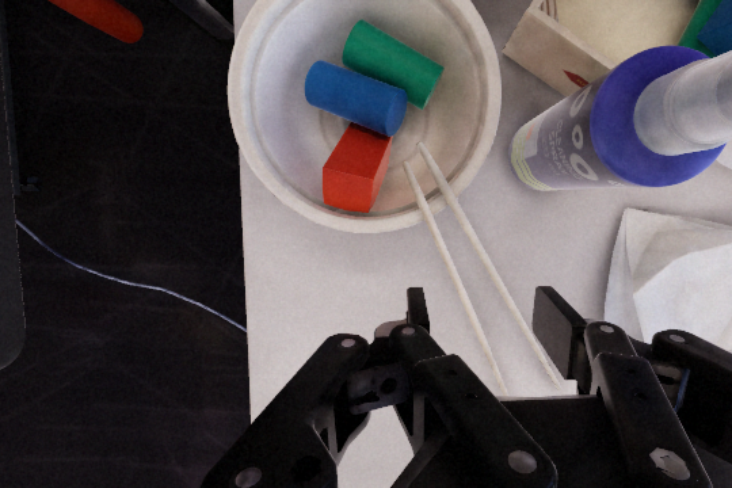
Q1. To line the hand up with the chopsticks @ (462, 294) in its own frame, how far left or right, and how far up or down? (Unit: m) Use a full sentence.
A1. The alignment correction needed for the chopsticks @ (462, 294) in the end effector's frame is 0.005 m right and 0.027 m down.

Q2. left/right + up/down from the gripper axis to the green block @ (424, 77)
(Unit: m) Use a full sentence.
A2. To line the gripper up with the green block @ (424, 77) in its own frame, it should move 0.019 m left and 0.104 m up.

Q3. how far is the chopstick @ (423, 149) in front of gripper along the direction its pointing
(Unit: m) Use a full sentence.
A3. Along the gripper's pointing direction, the chopstick @ (423, 149) lies ahead of the fingertips by 0.054 m.

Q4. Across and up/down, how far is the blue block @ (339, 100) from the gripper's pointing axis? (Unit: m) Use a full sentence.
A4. To center the blue block @ (339, 100) on the tool axis, the gripper moves 0.071 m left and 0.091 m up.

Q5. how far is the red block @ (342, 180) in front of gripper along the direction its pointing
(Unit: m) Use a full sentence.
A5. Along the gripper's pointing direction, the red block @ (342, 180) lies ahead of the fingertips by 0.062 m.

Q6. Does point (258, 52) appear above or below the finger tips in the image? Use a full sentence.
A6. In the image, point (258, 52) is above the finger tips.

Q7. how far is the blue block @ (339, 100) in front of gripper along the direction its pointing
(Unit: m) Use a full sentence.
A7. Along the gripper's pointing direction, the blue block @ (339, 100) lies ahead of the fingertips by 0.096 m.

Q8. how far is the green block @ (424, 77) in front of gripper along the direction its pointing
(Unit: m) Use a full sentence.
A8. Along the gripper's pointing direction, the green block @ (424, 77) lies ahead of the fingertips by 0.097 m.

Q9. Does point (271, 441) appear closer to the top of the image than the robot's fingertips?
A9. No.

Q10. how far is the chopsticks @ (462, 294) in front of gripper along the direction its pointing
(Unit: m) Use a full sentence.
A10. Along the gripper's pointing direction, the chopsticks @ (462, 294) lies ahead of the fingertips by 0.069 m.

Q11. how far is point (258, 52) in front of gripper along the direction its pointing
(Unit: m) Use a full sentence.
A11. Along the gripper's pointing direction, point (258, 52) lies ahead of the fingertips by 0.089 m.

